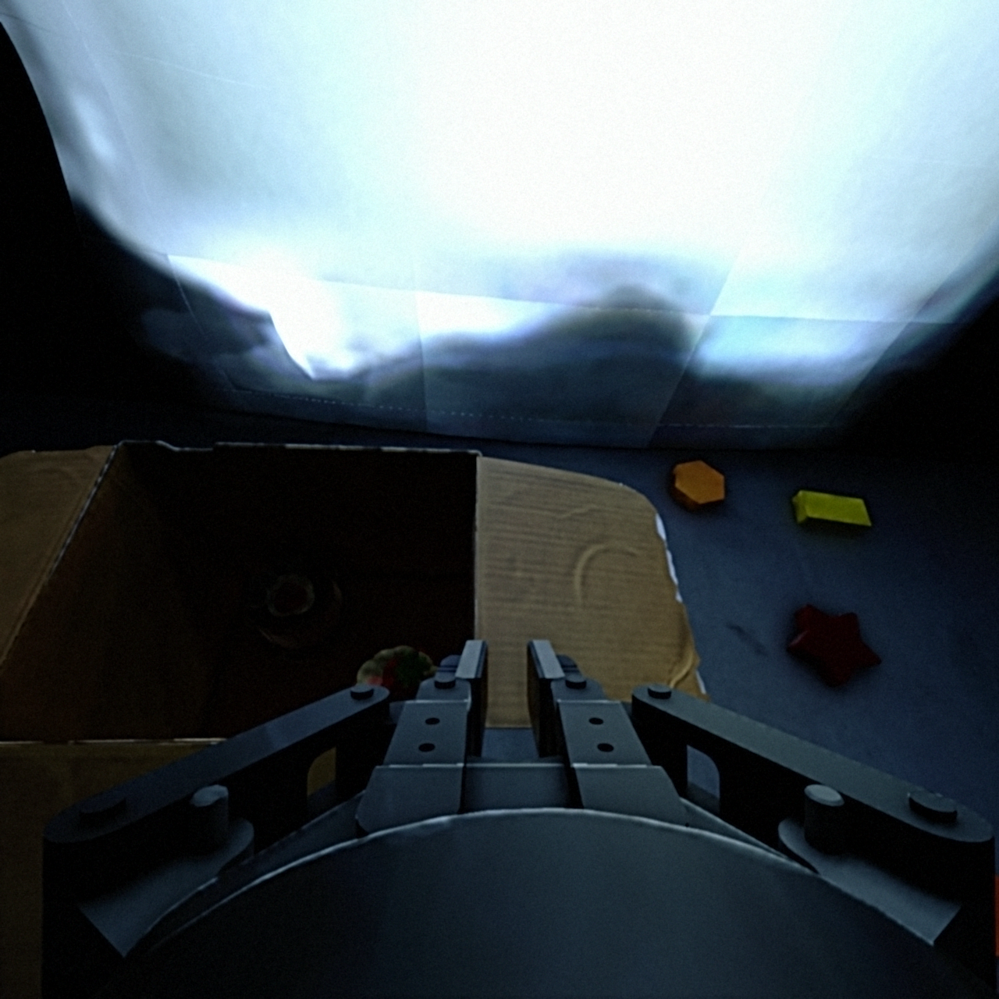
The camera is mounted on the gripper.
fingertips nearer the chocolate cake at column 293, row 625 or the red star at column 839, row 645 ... chocolate cake
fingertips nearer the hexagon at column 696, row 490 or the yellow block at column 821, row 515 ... hexagon
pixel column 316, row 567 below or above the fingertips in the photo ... above
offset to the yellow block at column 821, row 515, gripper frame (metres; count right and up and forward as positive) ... (0.295, 0.046, 0.286)
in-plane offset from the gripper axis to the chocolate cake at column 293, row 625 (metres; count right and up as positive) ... (-0.139, -0.025)
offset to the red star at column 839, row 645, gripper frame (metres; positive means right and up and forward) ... (0.263, -0.054, 0.220)
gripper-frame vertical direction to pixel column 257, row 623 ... down
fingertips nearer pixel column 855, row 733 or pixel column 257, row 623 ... pixel column 257, row 623
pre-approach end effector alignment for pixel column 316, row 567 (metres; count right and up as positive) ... (-0.132, 0.011)
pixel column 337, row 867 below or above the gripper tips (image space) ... below
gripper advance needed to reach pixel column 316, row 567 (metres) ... 0.184
